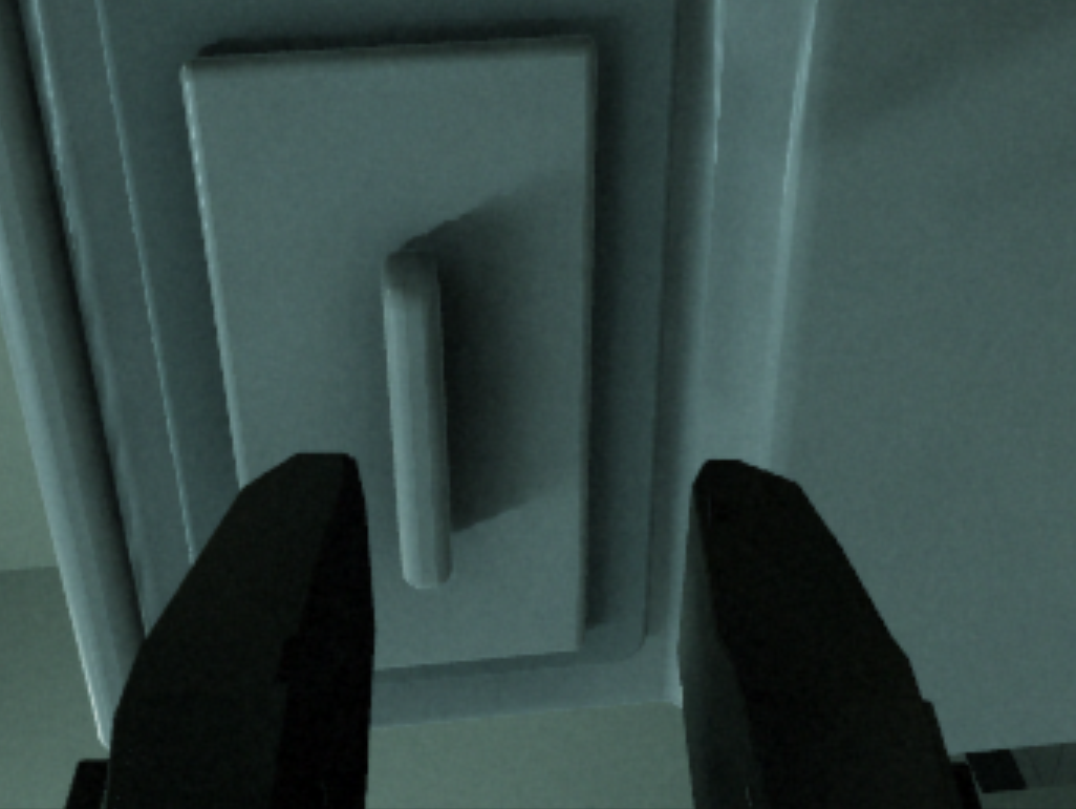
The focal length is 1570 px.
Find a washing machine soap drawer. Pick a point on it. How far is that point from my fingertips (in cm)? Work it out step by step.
Where the fingertips would meet: pixel (529, 513), depth ≈ 15.9 cm
Washing machine soap drawer: pixel (397, 265), depth ≈ 19.5 cm
Forward = object depth - fingertip depth = 19.5 - 15.9 = 3.6 cm
Right of the fingertips ≈ -1.6 cm
Down from the fingertips ≈ -2.8 cm
Total distance = sqrt(forward^2 + right^2 + down^2) = sqrt(3.6^2 + (-1.6)^2 + (-2.8)^2) = 4.8 cm
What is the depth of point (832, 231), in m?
0.193
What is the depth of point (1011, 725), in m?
0.250
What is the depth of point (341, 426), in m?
0.214
